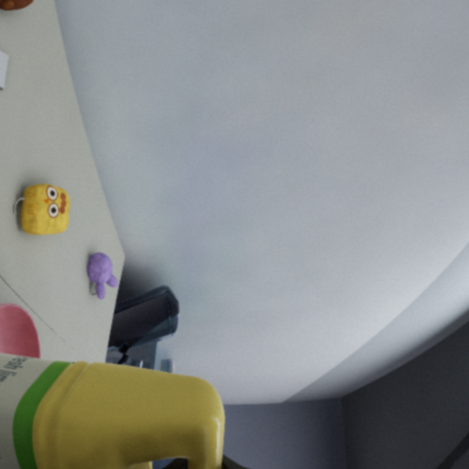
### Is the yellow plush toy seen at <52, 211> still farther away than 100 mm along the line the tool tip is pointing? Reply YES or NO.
YES

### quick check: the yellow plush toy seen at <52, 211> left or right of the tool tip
left

